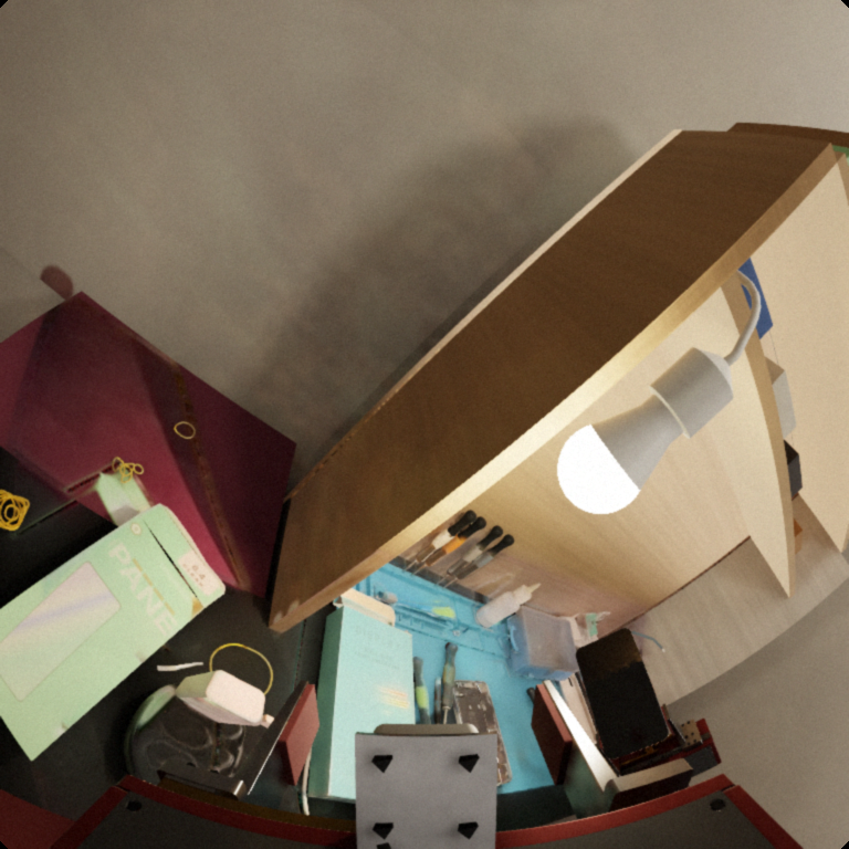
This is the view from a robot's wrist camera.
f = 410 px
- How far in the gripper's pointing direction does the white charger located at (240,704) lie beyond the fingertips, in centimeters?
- Around 5.8 centimetres.
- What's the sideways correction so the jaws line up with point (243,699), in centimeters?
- Left 11.4 centimetres.
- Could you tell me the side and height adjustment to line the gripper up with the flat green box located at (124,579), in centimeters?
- Left 22.9 centimetres, up 0.8 centimetres.
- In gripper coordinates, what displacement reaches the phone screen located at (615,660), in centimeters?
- Right 22.9 centimetres, down 14.5 centimetres, forward 26.9 centimetres.
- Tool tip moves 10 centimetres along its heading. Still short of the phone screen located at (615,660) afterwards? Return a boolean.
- True
